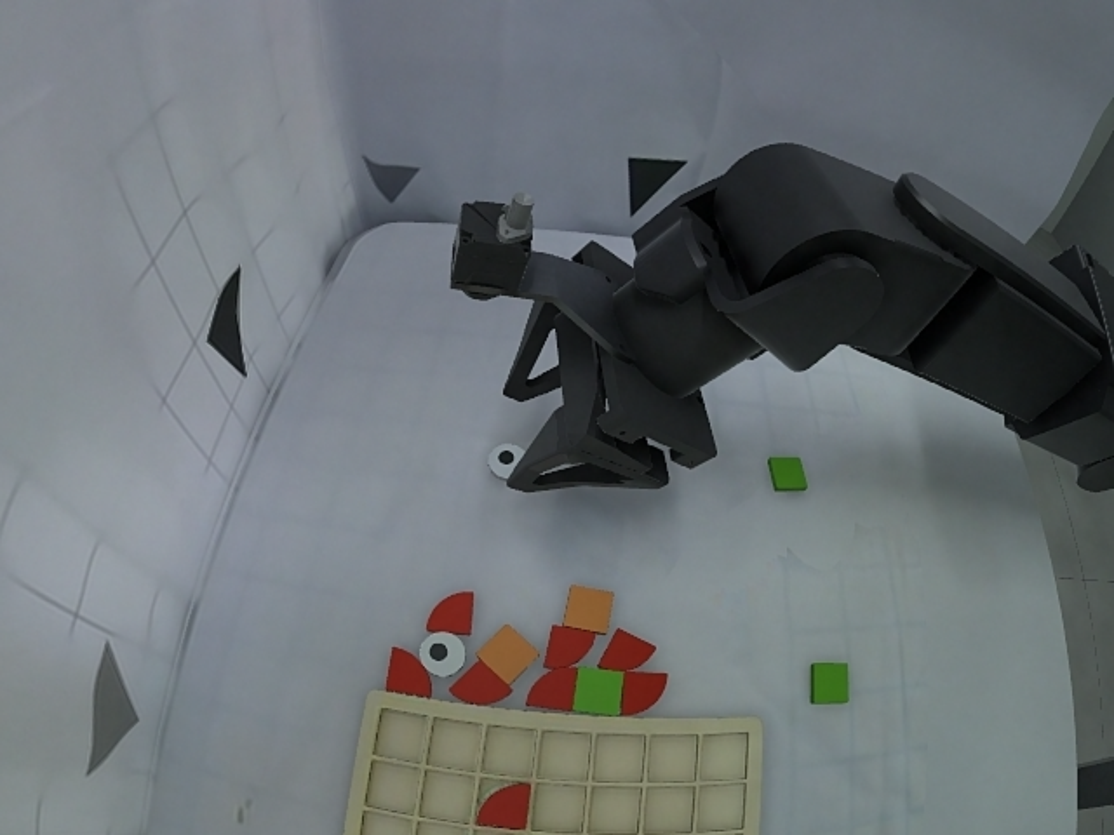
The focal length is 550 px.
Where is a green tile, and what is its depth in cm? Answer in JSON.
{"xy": [791, 475], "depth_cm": 35.3}
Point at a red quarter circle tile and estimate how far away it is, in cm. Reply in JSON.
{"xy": [507, 802], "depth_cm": 22.7}
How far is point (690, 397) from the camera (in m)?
0.24
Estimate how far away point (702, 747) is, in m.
0.25
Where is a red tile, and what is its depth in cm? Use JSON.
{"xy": [462, 613], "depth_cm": 28.6}
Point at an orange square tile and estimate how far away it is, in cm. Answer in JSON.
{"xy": [590, 611], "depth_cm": 29.2}
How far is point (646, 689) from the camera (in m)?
0.27
